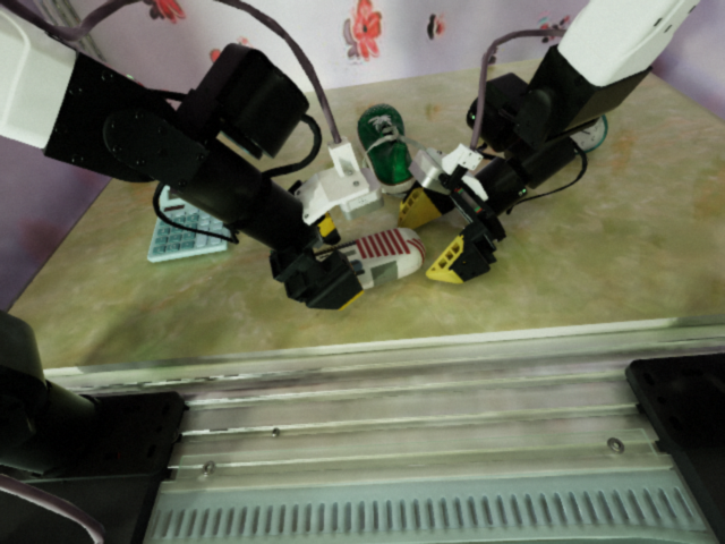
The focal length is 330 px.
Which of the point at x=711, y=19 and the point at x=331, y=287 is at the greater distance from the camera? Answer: point at x=711, y=19
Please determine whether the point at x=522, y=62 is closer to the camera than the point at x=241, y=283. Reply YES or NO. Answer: NO.
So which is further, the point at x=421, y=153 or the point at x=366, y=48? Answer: point at x=366, y=48
